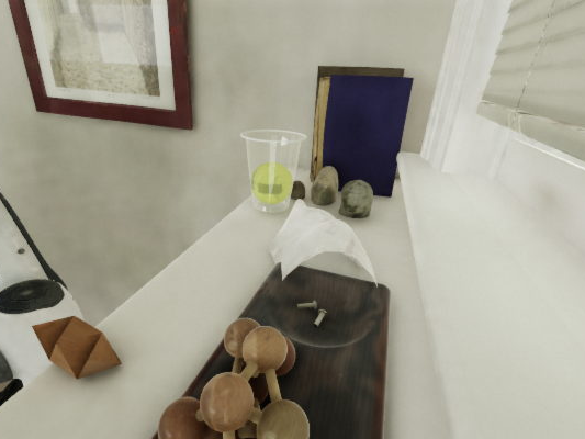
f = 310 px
Operator: Report the depth value at the small stone at (328, 186). [inches]
Robot: 19.8 inches
Operator: Need depth of pixel (216, 15) from the camera. [inches]
Robot: 25.4 inches
Operator: How much further away from here is the clear plastic cup at (267, 166) than the white crumpled sheet at (313, 238)? [inches]
Robot: 5.6 inches
Operator: Distance of pixel (10, 134) from the lens? [inches]
Robot: 35.5 inches
Operator: Is pixel (201, 382) nearer to the point the photo was taken from than pixel (401, 103)? Return a boolean.
Robot: true
Operator: depth of pixel (221, 56)
[inches]
Robot: 26.6 inches
Operator: Does pixel (132, 123) appear deeper in the image than pixel (394, 98)? Return a boolean.
Robot: true
Operator: Measure the straight-line distance from the white crumpled sheet at (313, 238) to the clear plastic cup at (267, 166). [inches]
Robot: 7.0 inches
